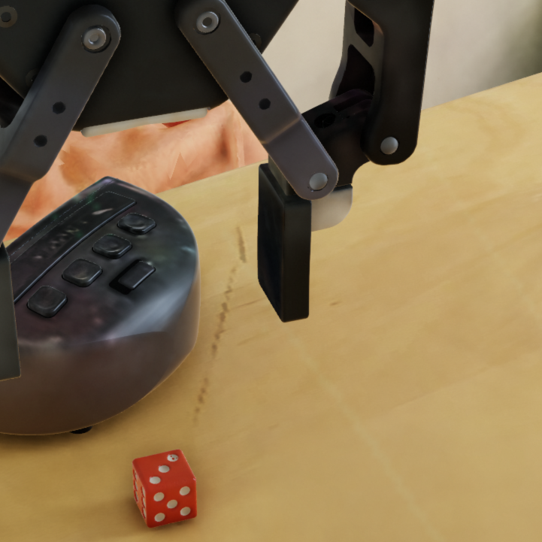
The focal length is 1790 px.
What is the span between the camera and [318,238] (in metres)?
0.61

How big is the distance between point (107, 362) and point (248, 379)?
0.06 metres

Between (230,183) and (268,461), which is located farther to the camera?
(230,183)

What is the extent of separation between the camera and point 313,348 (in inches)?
21.92

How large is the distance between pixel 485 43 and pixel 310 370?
0.54 metres

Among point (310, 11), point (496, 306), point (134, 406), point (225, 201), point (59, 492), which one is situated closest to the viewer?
point (59, 492)

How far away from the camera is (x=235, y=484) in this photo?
0.50 meters

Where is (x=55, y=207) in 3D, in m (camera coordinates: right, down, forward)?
(-0.096, -0.028, 0.794)

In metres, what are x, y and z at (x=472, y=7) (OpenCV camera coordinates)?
(0.116, -0.152, 1.031)

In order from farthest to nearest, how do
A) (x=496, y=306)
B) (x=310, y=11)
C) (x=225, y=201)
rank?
(x=310, y=11), (x=225, y=201), (x=496, y=306)

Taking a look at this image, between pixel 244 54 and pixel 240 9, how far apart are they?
1.0 centimetres

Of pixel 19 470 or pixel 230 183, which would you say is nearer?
pixel 19 470

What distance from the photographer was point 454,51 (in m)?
1.04

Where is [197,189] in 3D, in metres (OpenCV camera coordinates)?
(-0.026, -0.029, 0.635)

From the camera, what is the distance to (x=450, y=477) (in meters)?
0.51

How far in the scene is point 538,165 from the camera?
651 millimetres

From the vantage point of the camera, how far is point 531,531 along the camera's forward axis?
1.600 ft

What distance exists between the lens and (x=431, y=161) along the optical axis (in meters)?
0.65

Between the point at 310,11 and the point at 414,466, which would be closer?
the point at 414,466

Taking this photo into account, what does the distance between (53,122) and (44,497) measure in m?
0.14

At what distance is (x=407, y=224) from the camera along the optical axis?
61.7 centimetres

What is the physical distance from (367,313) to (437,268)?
0.116ft

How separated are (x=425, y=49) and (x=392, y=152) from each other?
28 mm
